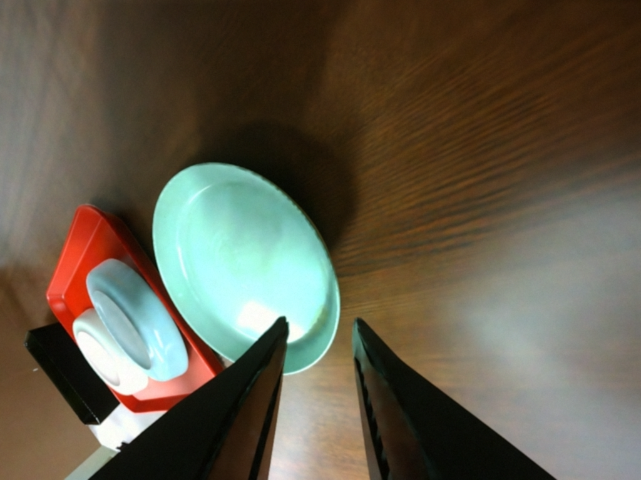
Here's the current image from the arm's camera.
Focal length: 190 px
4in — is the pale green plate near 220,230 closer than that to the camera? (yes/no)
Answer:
No.
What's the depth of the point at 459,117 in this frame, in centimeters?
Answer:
About 9.3cm.
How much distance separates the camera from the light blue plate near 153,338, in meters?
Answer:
About 0.206m.
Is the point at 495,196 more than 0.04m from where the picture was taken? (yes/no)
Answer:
Yes.
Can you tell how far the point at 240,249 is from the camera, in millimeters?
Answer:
About 167mm.
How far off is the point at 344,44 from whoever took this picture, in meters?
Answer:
About 0.101m.
